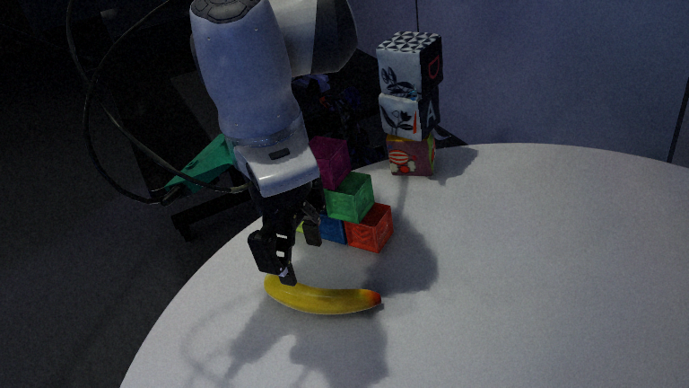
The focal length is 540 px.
Operator: The red-orange block at pixel column 376, row 237 or the multicolored soft block at pixel column 411, row 155: which one is nearer the camera?
A. the multicolored soft block B. the red-orange block
Robot: B.
Operator: camera to the yellow banana at pixel column 334, row 300 distance pls
A. 0.712 meters B. 0.426 meters
Robot: A.
Operator: Give me the range from the camera to the surface at column 35, row 311.
A. 1.156 meters B. 1.918 meters C. 0.697 meters
Robot: B.
Operator: Which is the far one, the white block at pixel column 423, row 121 or the surface at column 219, row 333?
A. the white block at pixel column 423, row 121 B. the surface at column 219, row 333
Robot: A.
Operator: Which one is deeper in the image, the green block at pixel column 344, row 208 or the surface at column 618, row 140?
A. the green block at pixel column 344, row 208 B. the surface at column 618, row 140
Robot: B.
Operator: For this image, is the camera closer to the surface at column 323, row 248 or not, when compared with the surface at column 593, row 313?
A. Yes B. No
Robot: B.
